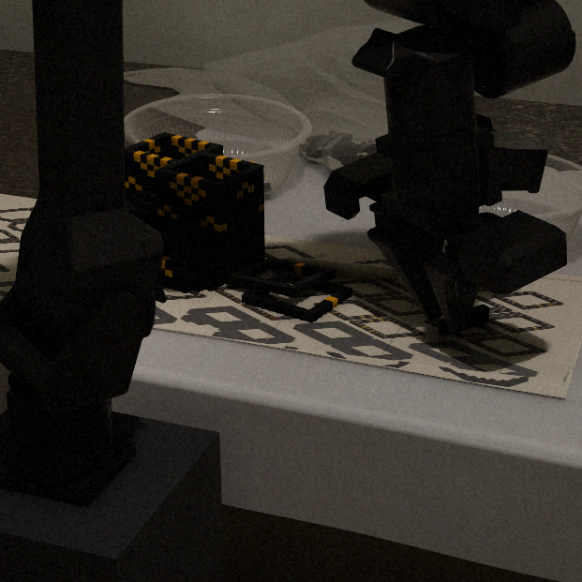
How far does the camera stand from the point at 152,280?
29.40 inches

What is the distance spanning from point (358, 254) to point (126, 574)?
415 mm

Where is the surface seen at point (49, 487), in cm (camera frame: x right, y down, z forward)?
(-13.8, 11.2, 76.6)

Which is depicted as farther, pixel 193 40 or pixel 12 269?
pixel 193 40

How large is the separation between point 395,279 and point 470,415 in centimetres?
20.6

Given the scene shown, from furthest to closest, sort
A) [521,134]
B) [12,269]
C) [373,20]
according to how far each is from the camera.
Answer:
[373,20]
[521,134]
[12,269]

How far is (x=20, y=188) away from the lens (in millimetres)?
1223

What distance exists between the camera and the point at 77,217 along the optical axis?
71.9 centimetres

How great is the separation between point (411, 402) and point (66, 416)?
23.3 centimetres

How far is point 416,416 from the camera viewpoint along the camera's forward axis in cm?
84.7

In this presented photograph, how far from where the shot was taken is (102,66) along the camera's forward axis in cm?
69.6

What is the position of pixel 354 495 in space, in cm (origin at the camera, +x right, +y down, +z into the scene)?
(4.1, 13.2, 87.0)

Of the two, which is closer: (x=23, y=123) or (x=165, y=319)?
(x=165, y=319)

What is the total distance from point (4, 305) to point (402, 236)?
286 mm

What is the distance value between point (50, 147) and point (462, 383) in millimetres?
325

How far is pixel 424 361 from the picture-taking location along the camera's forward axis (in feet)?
2.968

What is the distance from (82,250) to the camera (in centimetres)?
71.7

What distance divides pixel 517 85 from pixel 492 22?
0.066 meters

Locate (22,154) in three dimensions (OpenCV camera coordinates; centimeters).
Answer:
(-26.3, -13.4, 131.1)

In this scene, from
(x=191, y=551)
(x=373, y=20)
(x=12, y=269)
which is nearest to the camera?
(x=191, y=551)

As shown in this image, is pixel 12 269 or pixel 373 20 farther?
pixel 373 20

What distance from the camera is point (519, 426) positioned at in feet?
2.742

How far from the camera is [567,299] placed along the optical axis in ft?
3.267
